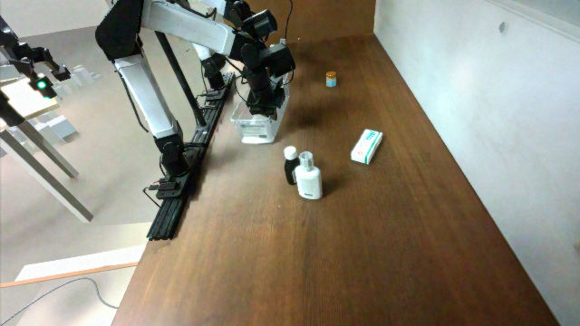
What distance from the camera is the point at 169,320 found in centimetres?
51.3

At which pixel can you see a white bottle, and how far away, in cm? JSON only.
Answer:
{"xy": [305, 187], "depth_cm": 65.2}

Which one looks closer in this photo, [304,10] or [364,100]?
[364,100]

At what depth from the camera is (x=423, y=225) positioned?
586mm

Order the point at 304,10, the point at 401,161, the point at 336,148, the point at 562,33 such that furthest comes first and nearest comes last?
the point at 304,10
the point at 336,148
the point at 401,161
the point at 562,33

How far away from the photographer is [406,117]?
0.874m

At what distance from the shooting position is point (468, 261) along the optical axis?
518mm

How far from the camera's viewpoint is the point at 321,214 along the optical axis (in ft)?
2.110

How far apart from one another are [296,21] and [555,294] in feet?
4.810

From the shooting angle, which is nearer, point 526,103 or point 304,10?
point 526,103

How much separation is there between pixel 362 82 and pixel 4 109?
5.257 ft

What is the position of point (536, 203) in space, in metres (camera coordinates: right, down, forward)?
(0.428, 0.070, 0.454)

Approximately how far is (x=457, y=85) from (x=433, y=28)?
221 mm

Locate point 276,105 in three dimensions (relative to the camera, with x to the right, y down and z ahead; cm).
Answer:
(-3.6, -15.8, 71.8)

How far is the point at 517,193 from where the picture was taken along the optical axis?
0.498 meters

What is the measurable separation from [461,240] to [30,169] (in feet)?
6.389

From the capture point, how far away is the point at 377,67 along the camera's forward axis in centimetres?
115.7

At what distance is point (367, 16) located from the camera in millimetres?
1407
